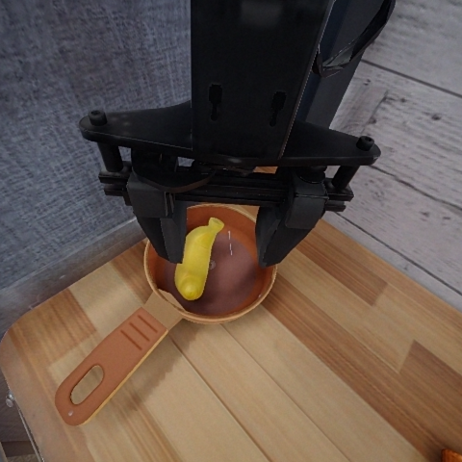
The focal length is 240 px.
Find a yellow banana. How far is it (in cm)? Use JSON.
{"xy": [189, 272], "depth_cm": 15.5}
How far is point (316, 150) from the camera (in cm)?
7.9
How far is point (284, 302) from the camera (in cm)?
17.4
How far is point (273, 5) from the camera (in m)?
0.046
